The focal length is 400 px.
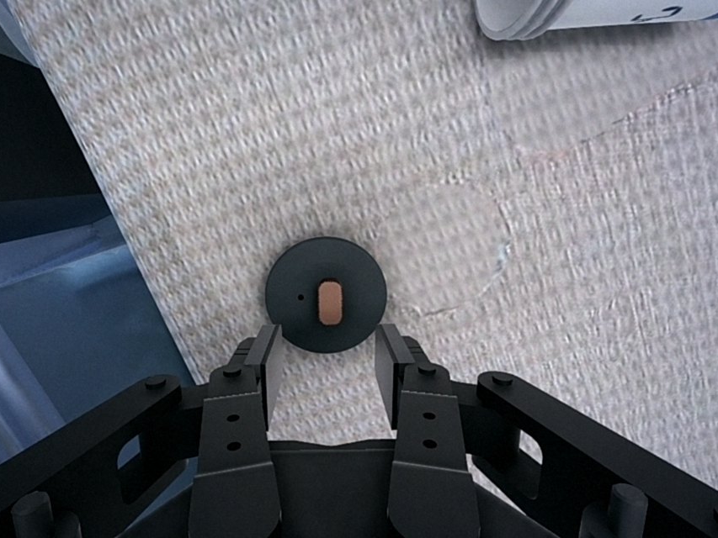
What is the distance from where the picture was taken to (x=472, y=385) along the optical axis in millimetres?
115

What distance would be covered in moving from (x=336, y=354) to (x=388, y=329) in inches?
3.03

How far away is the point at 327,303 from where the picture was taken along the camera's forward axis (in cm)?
19.1

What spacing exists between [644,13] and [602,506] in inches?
6.81

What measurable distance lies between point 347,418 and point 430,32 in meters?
0.200

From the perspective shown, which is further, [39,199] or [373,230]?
[39,199]

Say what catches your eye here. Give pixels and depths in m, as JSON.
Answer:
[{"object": "black round kettle lid", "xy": [306, 292], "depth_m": 0.195}]

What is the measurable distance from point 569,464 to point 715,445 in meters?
0.250

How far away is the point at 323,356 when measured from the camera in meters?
0.214

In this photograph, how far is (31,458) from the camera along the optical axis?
7.2 centimetres

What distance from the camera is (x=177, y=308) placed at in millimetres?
200

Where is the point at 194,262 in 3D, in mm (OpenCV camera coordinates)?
(-83, -3, 196)

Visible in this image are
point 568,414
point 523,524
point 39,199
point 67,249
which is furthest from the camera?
point 67,249

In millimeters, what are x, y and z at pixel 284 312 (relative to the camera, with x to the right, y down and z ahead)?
(-37, 21, 197)

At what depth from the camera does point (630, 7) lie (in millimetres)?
153

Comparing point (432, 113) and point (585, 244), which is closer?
point (432, 113)

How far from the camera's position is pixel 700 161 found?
213mm

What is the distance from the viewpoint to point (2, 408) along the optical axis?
0.255 m
